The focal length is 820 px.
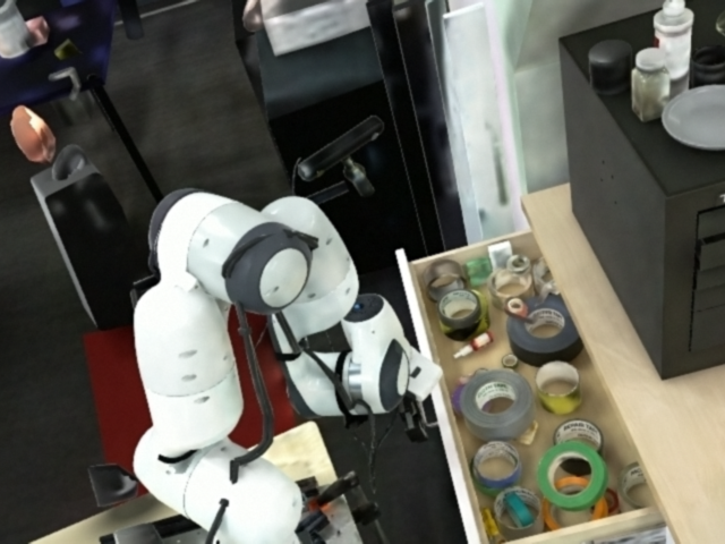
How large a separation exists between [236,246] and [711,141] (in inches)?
27.32

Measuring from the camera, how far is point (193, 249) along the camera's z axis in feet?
2.956

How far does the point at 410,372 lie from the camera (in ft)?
4.317

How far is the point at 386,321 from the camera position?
1.240 m

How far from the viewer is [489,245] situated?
1.818m

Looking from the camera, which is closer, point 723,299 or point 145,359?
point 145,359

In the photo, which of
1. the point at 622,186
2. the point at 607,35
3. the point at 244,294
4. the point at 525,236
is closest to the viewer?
the point at 244,294

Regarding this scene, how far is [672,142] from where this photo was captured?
1177mm

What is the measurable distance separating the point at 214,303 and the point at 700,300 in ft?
2.469

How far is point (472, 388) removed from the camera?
1572mm

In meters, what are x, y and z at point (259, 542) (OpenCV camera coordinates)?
(-0.123, 0.324, 0.979)

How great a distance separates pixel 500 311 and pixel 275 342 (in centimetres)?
76.4

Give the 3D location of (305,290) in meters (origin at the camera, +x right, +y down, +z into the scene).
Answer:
(-0.071, 0.023, 1.012)

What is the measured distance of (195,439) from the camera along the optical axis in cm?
95.1

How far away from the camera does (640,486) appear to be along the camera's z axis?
143.2 cm

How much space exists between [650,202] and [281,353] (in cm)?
56.8

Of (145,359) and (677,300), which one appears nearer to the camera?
(145,359)
